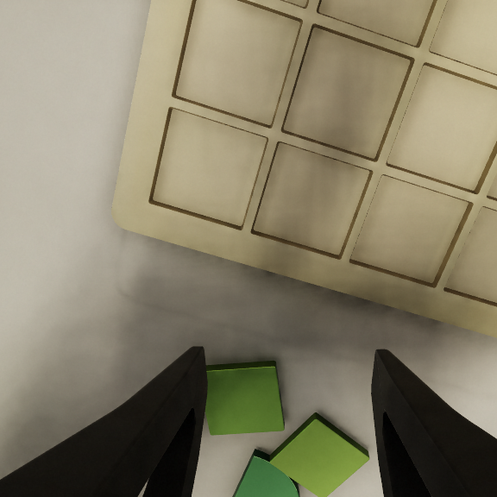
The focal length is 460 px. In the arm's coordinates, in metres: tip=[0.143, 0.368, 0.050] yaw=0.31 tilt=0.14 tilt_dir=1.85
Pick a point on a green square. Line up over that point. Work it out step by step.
Green square: pixel (238, 387)
Going straight down, the gripper lands at: (290, 305)
Offset right in the image ≈ -0.016 m
Offset up in the image ≈ -0.028 m
Image right, in the arm's axes = (cos(yaw), sin(yaw)) = (cos(0.31), sin(0.31)) = (0.952, 0.305)
Image up, in the arm's axes = (-sin(yaw), cos(yaw)) = (-0.305, 0.952)
Move = offset right · image right + offset up · image up = -0.016 · (0.952, 0.305) + (-0.028) · (-0.305, 0.952) = (-0.007, -0.032) m
Target = tip + move = (0.143, 0.368) + (-0.007, -0.032) = (0.136, 0.336) m
Distance to move = √((-0.007)² + (-0.032)²) = 0.033 m
Lined up to begin with (within 0.02 m)? 0.033 ≥ 0.02, so no
